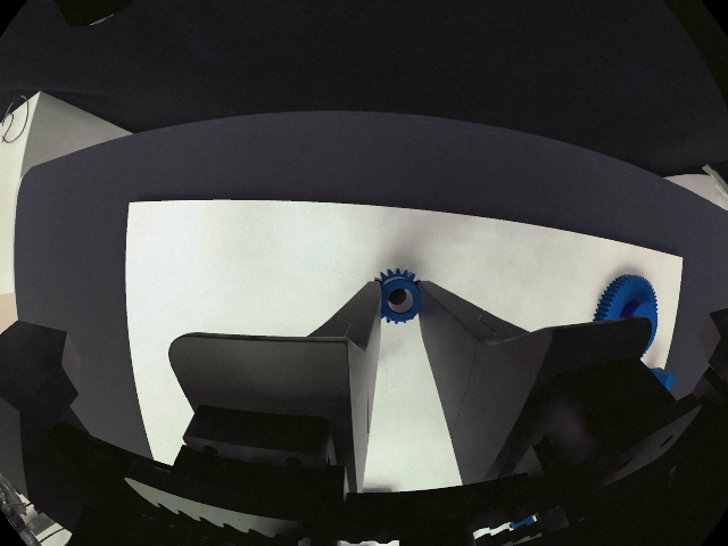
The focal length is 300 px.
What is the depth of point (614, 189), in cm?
13.9
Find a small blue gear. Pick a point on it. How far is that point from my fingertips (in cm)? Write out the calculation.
Where the fingertips would meet: pixel (394, 294), depth: about 11.2 cm
Small blue gear: pixel (389, 308), depth: about 10.6 cm
Ahead = object depth - fingertip depth = 10.6 - 11.2 = -0.6 cm
Right of the fingertips: about -0.2 cm
Down from the fingertips: about 0.5 cm
Distance = sqrt(ahead^2 + right^2 + down^2) = sqrt((-0.6)^2 + (-0.2)^2 + 0.5^2) = 0.8 cm
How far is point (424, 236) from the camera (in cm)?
13.6
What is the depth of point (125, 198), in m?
0.141
